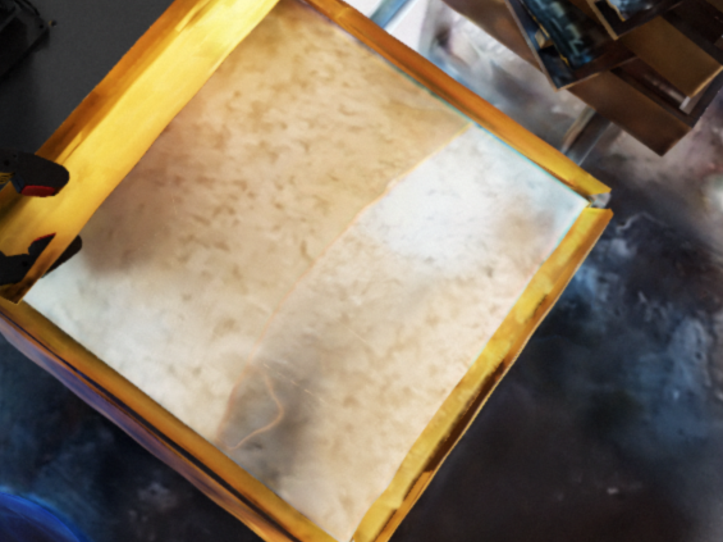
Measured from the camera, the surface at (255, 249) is 1.09 m away.
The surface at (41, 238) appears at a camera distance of 0.95 m.
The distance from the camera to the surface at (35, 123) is 1.39 m.
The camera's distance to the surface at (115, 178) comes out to 0.95 m.
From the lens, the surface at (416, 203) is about 1.12 m away.
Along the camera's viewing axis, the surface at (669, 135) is 1.35 m out.
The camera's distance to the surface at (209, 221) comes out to 1.10 m.
